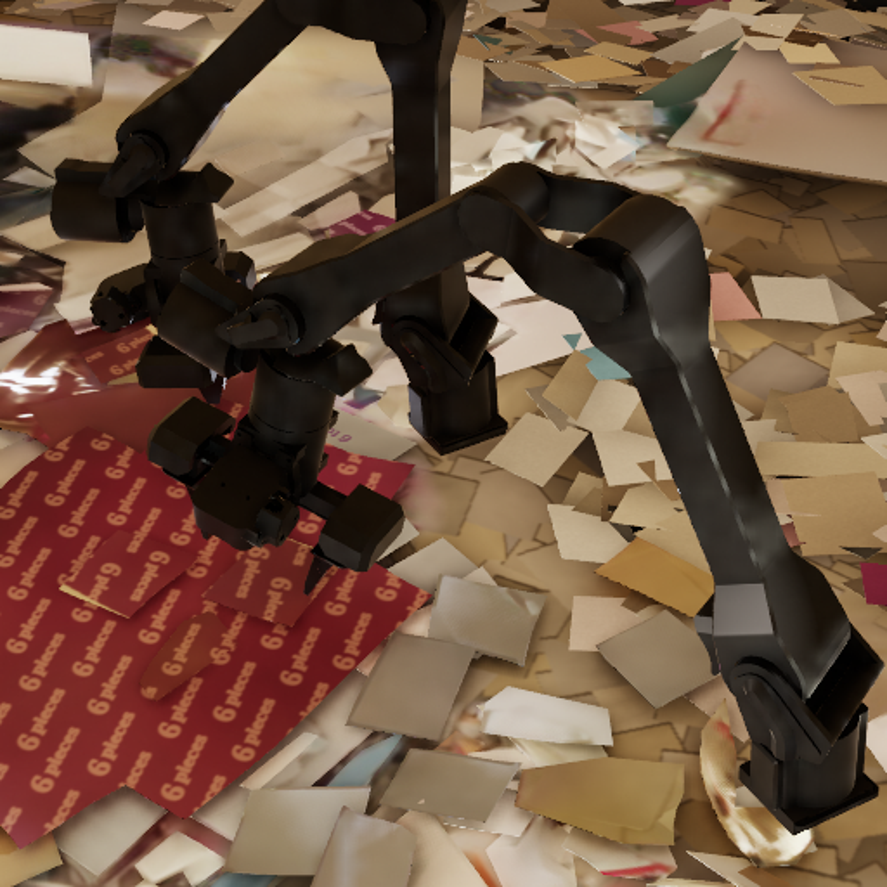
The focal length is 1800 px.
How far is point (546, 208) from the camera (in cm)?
105.3
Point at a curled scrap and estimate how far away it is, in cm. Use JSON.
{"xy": [756, 839], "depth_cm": 119.3}
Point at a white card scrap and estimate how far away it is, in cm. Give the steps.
Position in the image: (563, 725)
Opposite edges: (485, 708), (609, 725)
Span in pixels = sqrt((609 - 485)^2 + (725 - 708)^2) = 125 px
Real span ≈ 9.2 cm
Distance from the camera = focal length * real span / span in pixels = 1800 * 9.2 / 125 = 132.5 cm
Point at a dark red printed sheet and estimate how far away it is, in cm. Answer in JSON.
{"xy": [71, 678], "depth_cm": 135.7}
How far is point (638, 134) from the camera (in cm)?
187.1
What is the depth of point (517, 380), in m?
1.636
